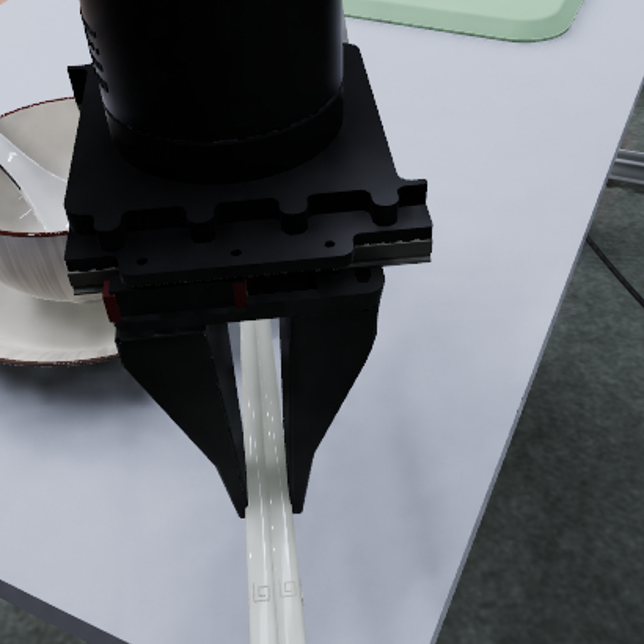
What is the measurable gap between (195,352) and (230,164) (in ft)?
0.140

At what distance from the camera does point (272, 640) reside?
0.206 meters

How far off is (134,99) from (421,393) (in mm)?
217

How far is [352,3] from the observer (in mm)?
649

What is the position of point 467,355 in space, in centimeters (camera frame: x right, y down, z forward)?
(6.6, 1.5, 38.0)

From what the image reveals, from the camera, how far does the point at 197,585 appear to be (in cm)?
29.6

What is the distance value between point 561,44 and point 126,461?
0.445 m

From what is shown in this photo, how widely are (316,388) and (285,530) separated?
50 mm

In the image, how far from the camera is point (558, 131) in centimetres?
52.1

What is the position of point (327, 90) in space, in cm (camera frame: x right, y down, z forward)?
(0.1, -5.1, 18.8)

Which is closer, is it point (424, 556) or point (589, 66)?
point (424, 556)

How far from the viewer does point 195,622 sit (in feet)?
0.936

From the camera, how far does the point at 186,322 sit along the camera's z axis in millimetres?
185

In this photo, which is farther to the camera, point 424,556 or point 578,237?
point 578,237

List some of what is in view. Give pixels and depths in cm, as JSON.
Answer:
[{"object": "white spoon", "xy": [51, 209], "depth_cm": 40.3}]

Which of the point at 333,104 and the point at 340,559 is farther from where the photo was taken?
the point at 340,559

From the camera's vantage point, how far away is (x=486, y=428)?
34.8 centimetres

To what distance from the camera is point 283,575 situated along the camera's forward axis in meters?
0.220
